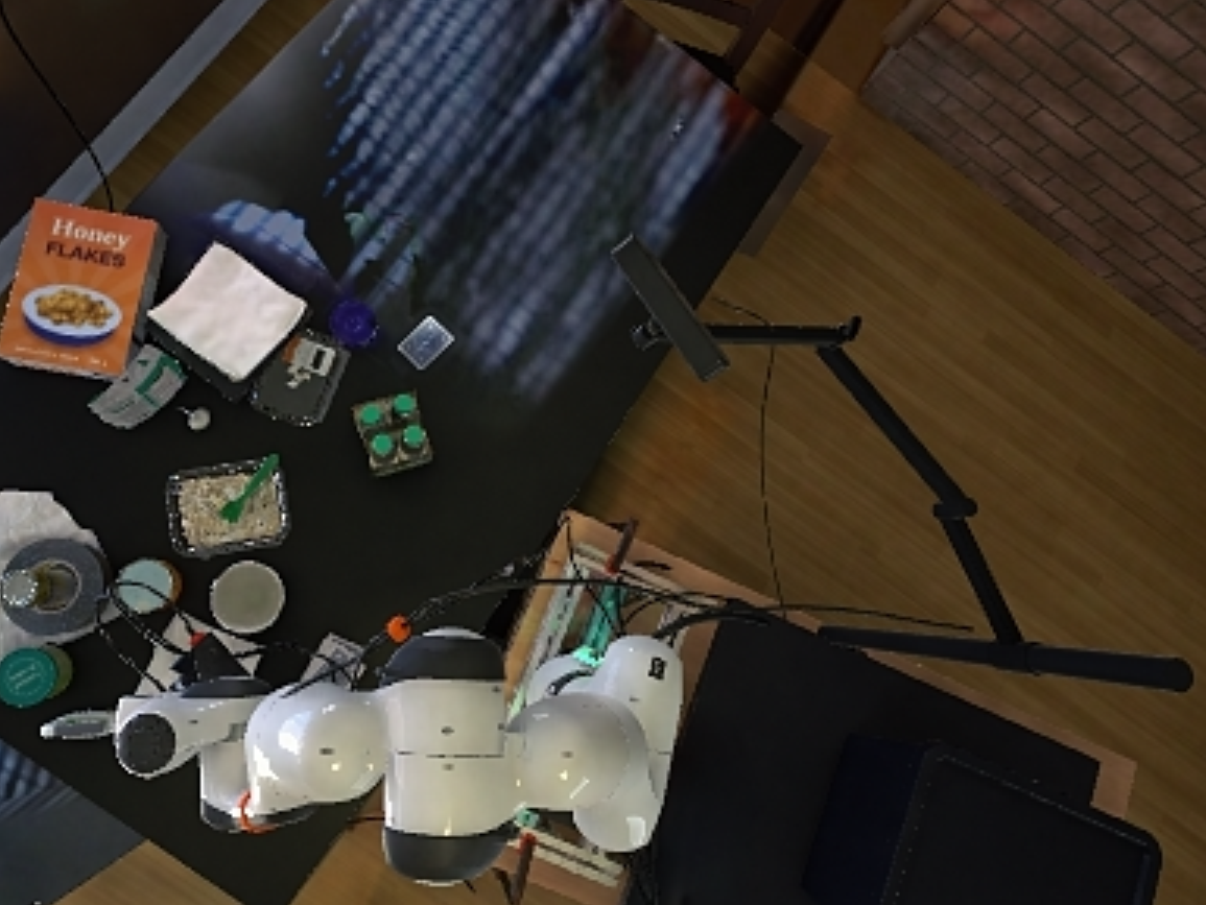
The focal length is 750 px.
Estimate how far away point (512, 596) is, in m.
1.983
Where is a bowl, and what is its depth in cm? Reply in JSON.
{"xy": [236, 609], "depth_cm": 127.0}
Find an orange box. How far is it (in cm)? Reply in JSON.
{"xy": [57, 308], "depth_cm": 126.1}
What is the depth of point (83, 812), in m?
1.465
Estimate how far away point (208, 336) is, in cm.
125.8
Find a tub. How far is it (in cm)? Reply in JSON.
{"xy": [900, 862], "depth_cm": 107.9}
